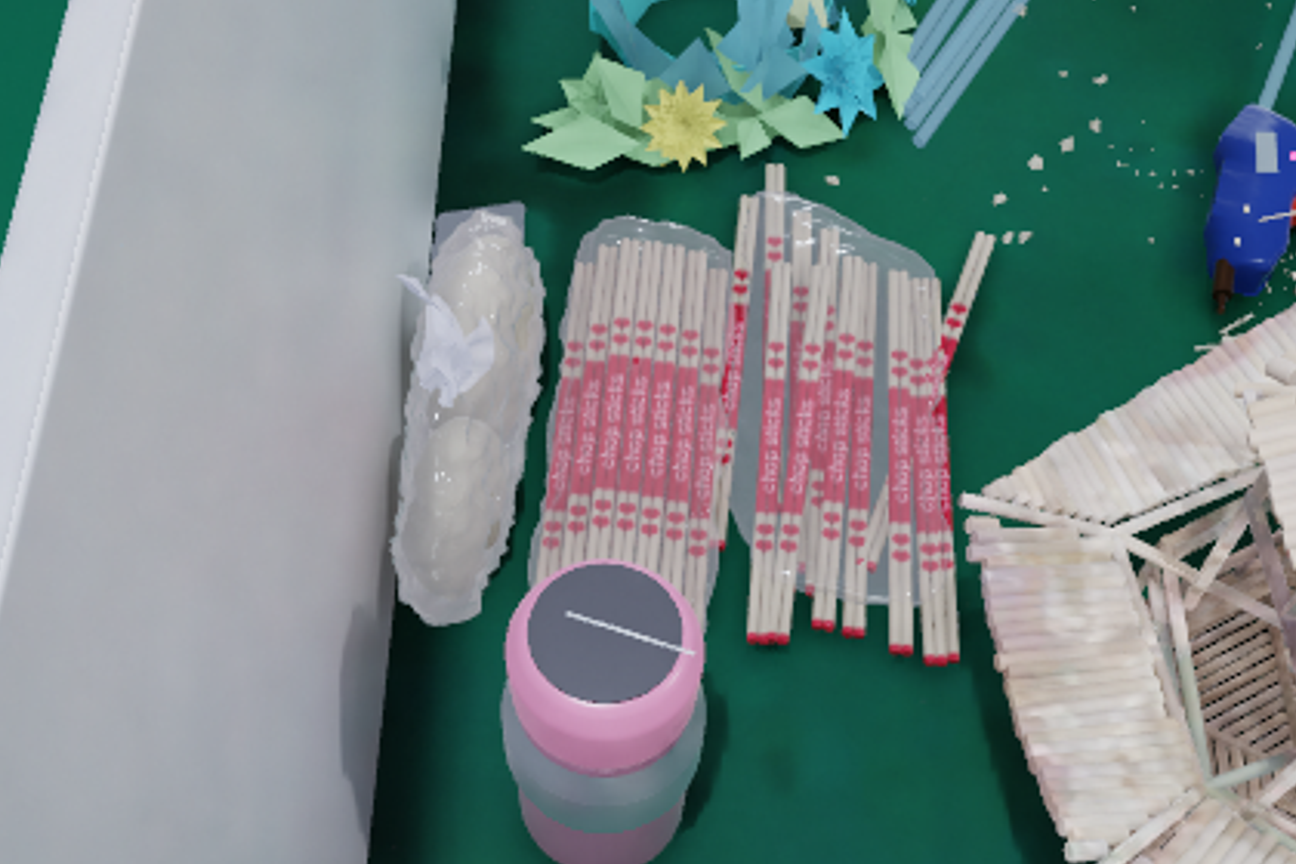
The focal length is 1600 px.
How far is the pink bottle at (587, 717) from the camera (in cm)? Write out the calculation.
Real size ≈ 7.0 cm
Edge pixels: (500, 717), (705, 717)
Apparent size = 705 - 500 = 205 px
Depth = focal length * real size / apparent size = 1600 * 7.0 / 205 = 54.6 cm
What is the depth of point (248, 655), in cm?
40.8
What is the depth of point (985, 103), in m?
0.801
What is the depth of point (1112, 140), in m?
0.787
